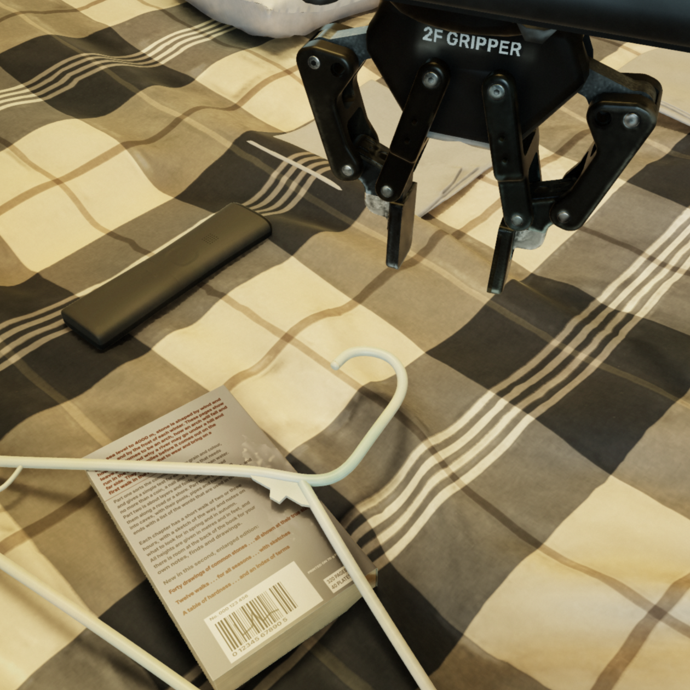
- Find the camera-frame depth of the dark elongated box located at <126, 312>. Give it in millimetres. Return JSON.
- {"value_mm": 590}
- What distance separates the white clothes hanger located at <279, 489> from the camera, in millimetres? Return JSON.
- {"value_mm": 457}
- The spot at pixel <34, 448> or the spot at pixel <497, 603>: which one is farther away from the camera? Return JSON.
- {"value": "spot at pixel <34, 448>"}
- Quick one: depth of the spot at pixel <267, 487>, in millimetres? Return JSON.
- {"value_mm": 460}
